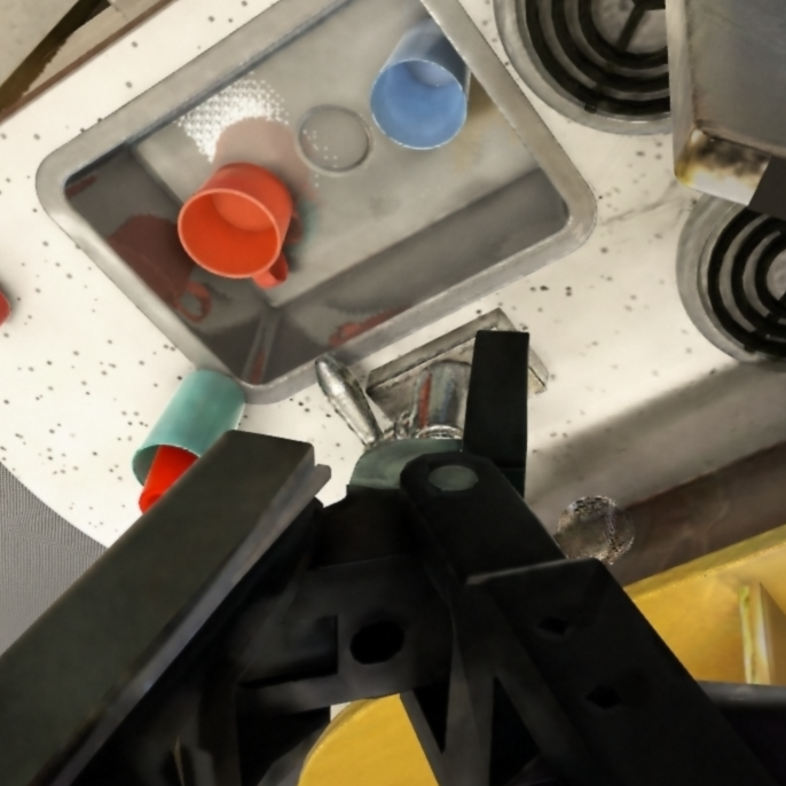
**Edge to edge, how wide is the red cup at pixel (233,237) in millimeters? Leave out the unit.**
60

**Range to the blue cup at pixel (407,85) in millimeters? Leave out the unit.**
676

